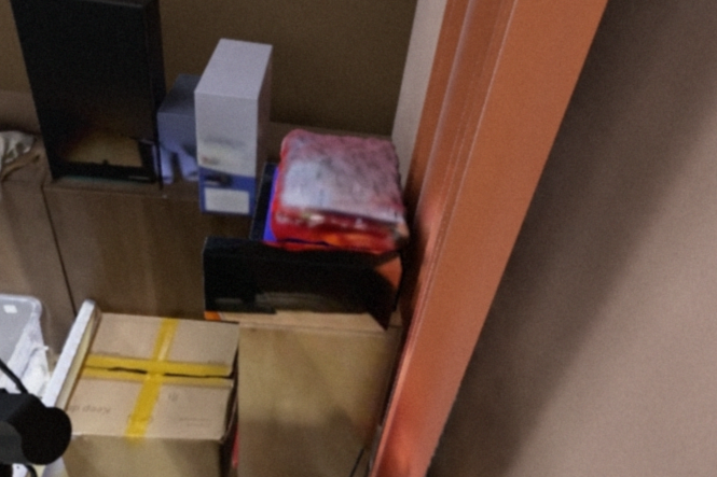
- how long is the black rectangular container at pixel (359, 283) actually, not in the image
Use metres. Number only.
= 0.32
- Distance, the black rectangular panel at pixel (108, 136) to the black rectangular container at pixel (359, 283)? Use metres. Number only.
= 0.72
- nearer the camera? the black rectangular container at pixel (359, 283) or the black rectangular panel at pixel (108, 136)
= black rectangular container
